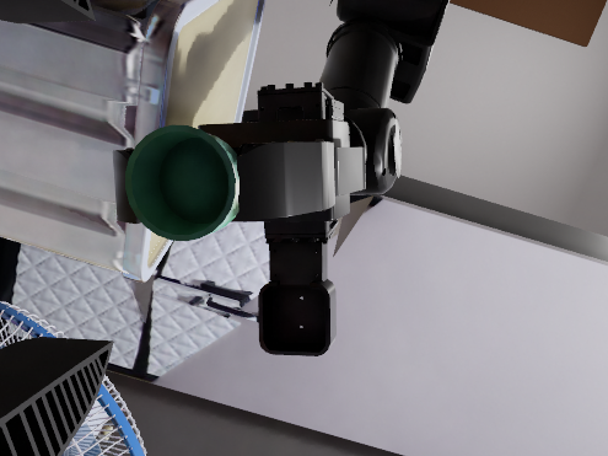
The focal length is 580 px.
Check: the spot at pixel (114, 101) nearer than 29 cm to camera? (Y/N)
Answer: N
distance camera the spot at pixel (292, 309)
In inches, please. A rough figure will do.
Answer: ~16 in
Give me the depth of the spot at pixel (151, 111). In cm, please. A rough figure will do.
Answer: ~45 cm
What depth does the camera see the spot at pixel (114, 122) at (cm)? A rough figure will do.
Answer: ~47 cm
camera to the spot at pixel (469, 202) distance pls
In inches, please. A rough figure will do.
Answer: ~49 in
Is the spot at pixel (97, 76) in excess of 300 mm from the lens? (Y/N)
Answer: Y
